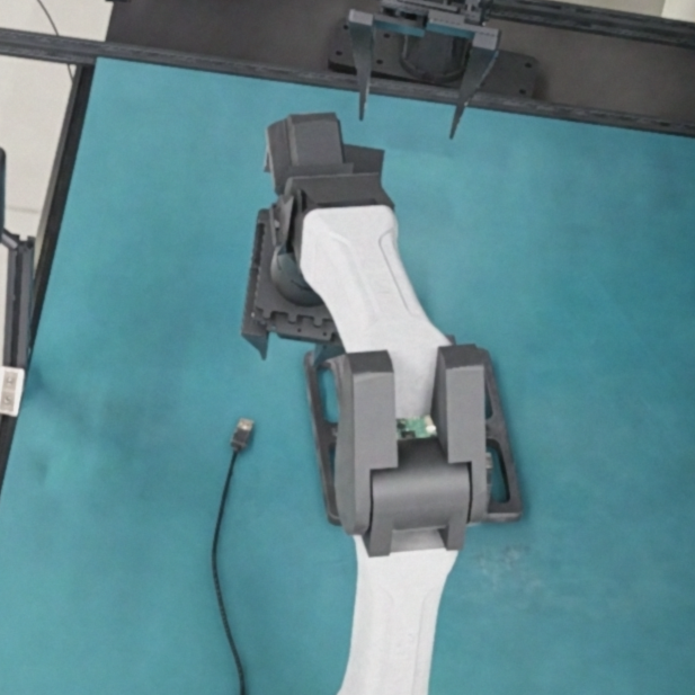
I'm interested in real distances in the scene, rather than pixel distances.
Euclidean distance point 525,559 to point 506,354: 23 centimetres
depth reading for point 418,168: 277 centimetres
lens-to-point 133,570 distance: 240 centimetres
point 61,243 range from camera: 264 centimetres
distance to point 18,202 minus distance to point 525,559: 128 centimetres
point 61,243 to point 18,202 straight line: 110 centimetres
